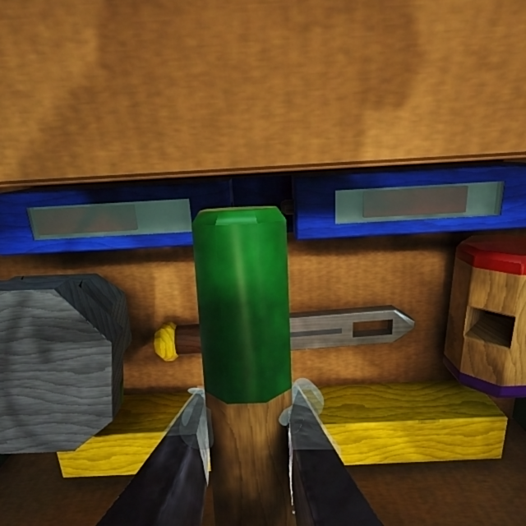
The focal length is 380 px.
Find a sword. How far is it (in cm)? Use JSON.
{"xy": [302, 331], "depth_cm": 20.1}
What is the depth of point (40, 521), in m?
0.182
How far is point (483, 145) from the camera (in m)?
0.106
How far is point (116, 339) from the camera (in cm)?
15.2
